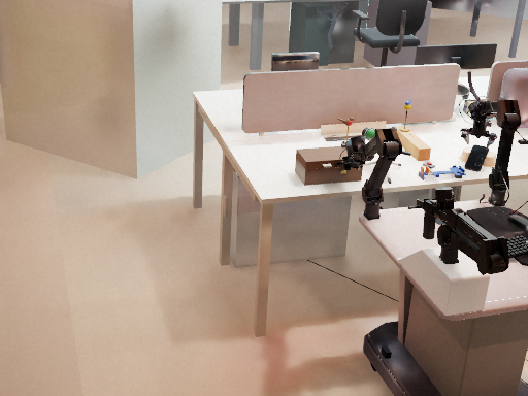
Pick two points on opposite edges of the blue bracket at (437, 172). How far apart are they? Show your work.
Physical size ≈ 23.1 cm
Endpoints: (417, 173), (464, 171)
Size in the image = √((464 - 417)² + (173 - 171)²) = 47 px
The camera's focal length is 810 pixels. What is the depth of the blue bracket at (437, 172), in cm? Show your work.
Depth = focal length · physical size / size in the image = 810 · 23.1 / 47 = 398.1 cm
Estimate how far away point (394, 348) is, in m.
3.629
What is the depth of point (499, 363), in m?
3.188
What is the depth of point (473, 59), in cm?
497.2
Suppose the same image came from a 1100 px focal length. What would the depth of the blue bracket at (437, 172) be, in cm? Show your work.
Depth = focal length · physical size / size in the image = 1100 · 23.1 / 47 = 540.6 cm
